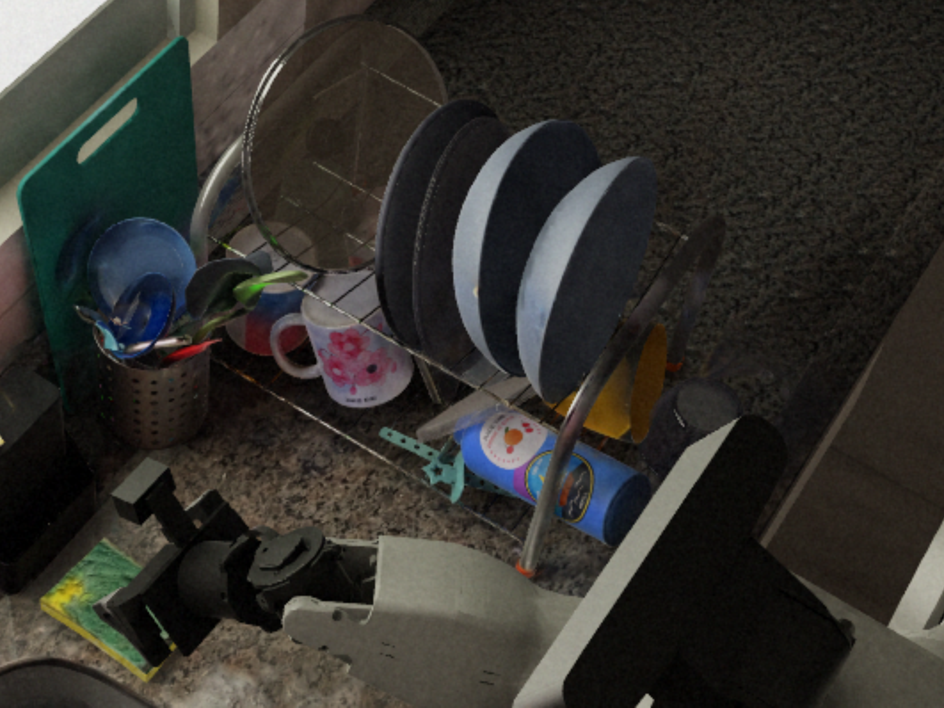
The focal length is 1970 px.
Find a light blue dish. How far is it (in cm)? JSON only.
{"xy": [601, 221], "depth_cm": 163.5}
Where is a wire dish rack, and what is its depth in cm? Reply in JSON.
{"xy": [559, 461], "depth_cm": 155.1}
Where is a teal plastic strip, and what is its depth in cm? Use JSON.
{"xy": [456, 481], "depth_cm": 169.3}
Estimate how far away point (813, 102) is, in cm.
208.2
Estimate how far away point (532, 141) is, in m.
1.60
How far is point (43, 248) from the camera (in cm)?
157.6
